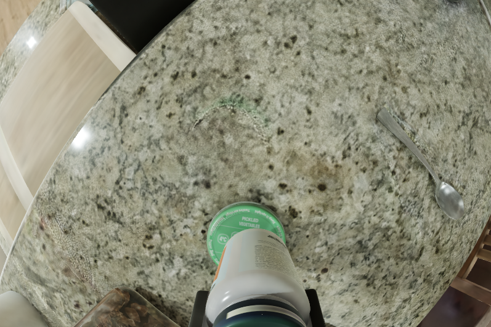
How far must the jaws travel forward to reach the level of the silver spoon at pixel (453, 207)?
around 3.8 in
Is the silver spoon at pixel (453, 207) found on the right side of the jaws from the camera's view? Return a boolean.
true
